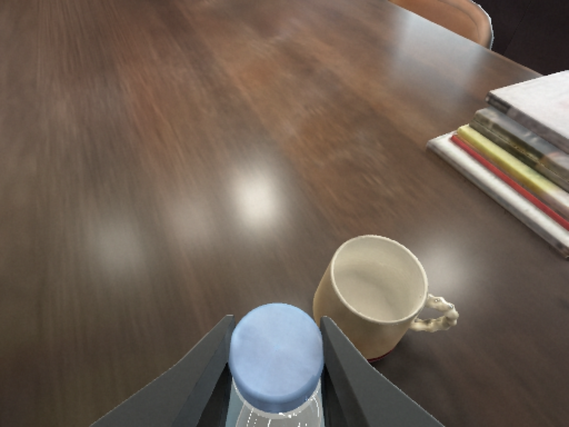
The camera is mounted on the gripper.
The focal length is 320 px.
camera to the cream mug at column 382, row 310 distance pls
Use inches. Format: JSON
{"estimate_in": 12.9}
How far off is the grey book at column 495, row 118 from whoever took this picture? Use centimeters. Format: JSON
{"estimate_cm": 46.7}
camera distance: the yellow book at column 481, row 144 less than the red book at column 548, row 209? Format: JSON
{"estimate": false}
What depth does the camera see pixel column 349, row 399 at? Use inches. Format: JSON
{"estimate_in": 2.6}
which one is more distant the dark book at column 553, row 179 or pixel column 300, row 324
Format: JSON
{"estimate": "dark book at column 553, row 179"}
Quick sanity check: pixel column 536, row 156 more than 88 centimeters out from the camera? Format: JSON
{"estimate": false}
